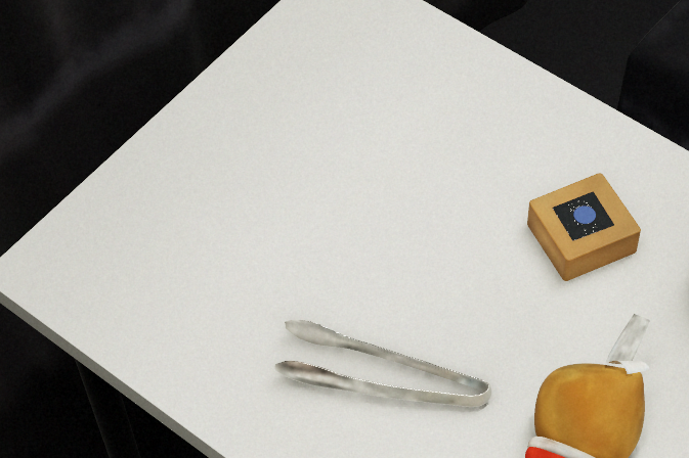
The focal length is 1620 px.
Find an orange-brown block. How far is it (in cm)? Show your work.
Pixel: (587, 239)
Opposite edges: (540, 244), (627, 208)
Size in pixels = sqrt((627 - 540)**2 + (244 - 208)**2) = 94 px
True size ~ 9.8 cm
Distance from the camera = focal length * true size / size in pixels = 1620 * 9.8 / 94 = 168.9 cm
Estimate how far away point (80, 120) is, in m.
2.138
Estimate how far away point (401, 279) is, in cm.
174.4
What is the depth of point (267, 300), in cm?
174.4
